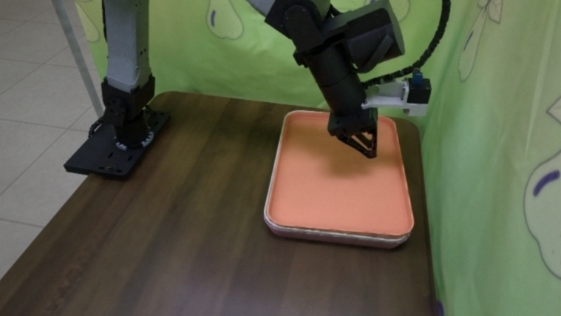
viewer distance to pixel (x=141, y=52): 60 centimeters.
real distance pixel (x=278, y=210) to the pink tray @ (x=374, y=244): 15 centimeters.
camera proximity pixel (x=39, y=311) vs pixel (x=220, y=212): Pixel (x=39, y=311).
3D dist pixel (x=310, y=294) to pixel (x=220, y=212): 20 centimeters.
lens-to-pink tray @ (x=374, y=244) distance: 56 centimeters.
